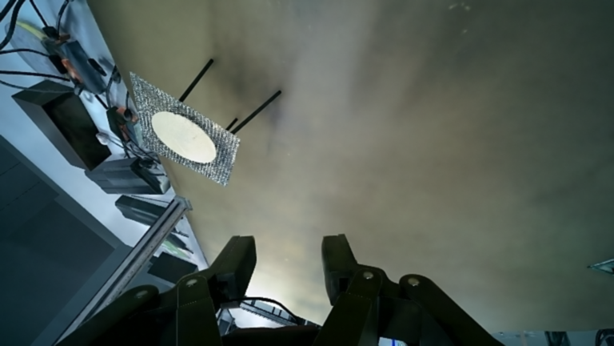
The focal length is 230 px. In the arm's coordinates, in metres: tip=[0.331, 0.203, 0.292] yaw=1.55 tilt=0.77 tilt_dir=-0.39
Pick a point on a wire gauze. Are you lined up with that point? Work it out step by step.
Wire gauze: pixel (193, 143)
Where the gripper would land if it went straight down: (349, 87)
Offset right in the image ≈ -0.165 m
Offset up in the image ≈ -0.029 m
Image right, in the arm's axes = (cos(yaw), sin(yaw)) = (cos(1.55), sin(1.55)) = (0.021, 1.000)
Image up, in the arm's axes = (-sin(yaw), cos(yaw)) = (-1.000, 0.021)
Move = offset right × image right + offset up × image up = -0.165 × (0.021, 1.000) + (-0.029) × (-1.000, 0.021) = (0.026, -0.166) m
Target = tip + move = (0.331, 0.203) + (0.026, -0.166) = (0.357, 0.037) m
Distance to move = √(0.026² + (-0.166)²) = 0.168 m
Lined up (within 0.02 m)? 0.168 ≥ 0.02, so no
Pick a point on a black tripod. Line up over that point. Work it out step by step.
Black tripod: pixel (275, 95)
Where the gripper would land if it went straight down: (349, 87)
Offset right in the image ≈ -0.104 m
Offset up in the image ≈ -0.020 m
Image right, in the arm's axes = (cos(yaw), sin(yaw)) = (cos(1.55), sin(1.55)) = (0.021, 1.000)
Image up, in the arm's axes = (-sin(yaw), cos(yaw)) = (-1.000, 0.021)
Move = offset right × image right + offset up × image up = -0.104 × (0.021, 1.000) + (-0.020) × (-1.000, 0.021) = (0.018, -0.104) m
Target = tip + move = (0.331, 0.203) + (0.018, -0.104) = (0.349, 0.099) m
Distance to move = √(0.018² + (-0.104)²) = 0.106 m
Already lined up (within 0.02 m)? 0.106 ≥ 0.02, so no
